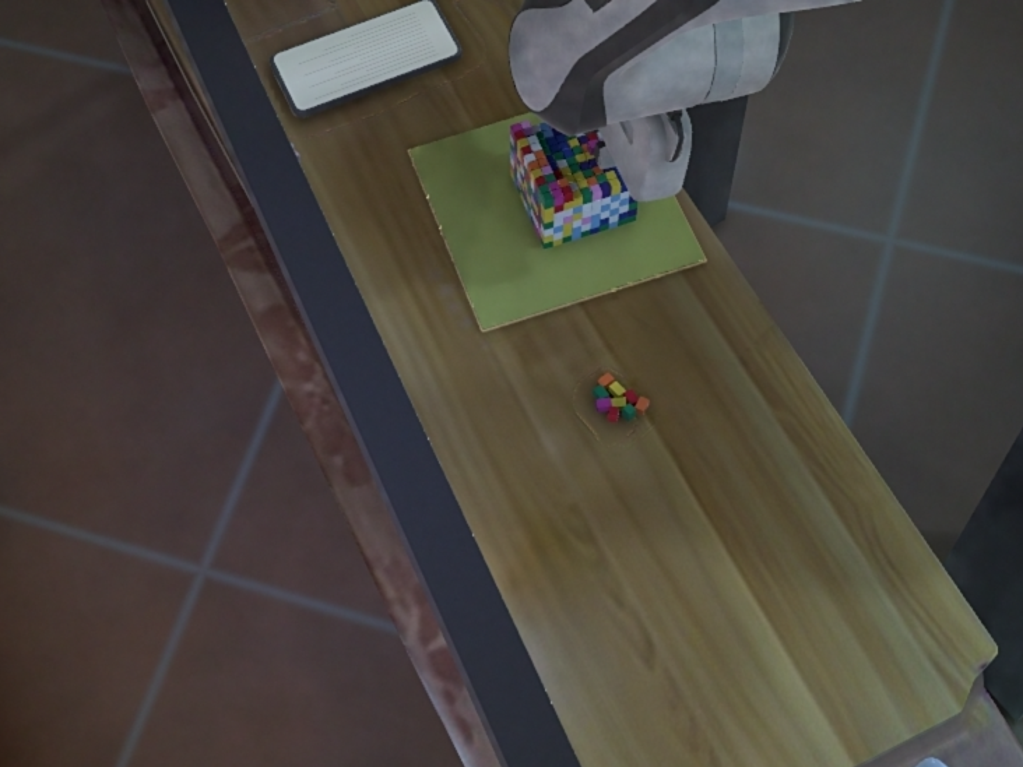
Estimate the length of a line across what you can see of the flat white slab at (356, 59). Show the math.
Physical span ≈ 16.0 cm
Edges: (280, 88), (449, 26)
Apparent span = √((449 - 280)² + (88 - 26)²) = 180 px
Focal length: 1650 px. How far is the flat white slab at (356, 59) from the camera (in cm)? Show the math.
Depth = focal length × physical span / apparent span = 1650 × 16.0 / 180 = 146.7 cm
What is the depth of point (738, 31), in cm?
103.5
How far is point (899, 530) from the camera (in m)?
1.212
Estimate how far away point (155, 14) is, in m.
1.510
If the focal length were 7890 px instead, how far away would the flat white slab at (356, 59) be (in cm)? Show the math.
Depth = focal length × physical span / apparent span = 7890 × 16.0 / 180 = 701.3 cm
